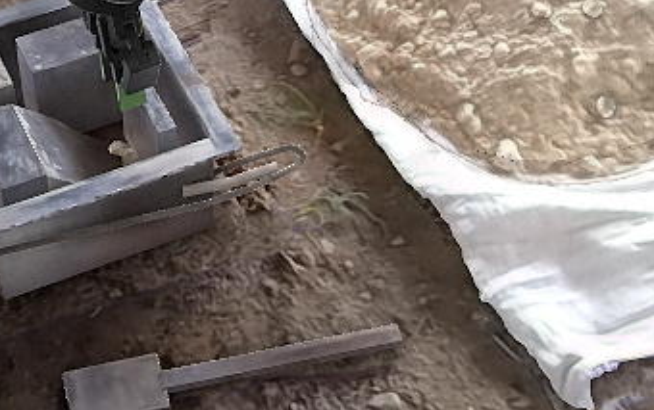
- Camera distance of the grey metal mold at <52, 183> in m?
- 1.36 metres.
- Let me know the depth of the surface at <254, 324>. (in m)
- 1.41 metres.
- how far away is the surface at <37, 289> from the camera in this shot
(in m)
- 1.42 metres.
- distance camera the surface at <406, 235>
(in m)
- 1.47 metres.
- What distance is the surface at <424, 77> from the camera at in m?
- 1.53 metres.
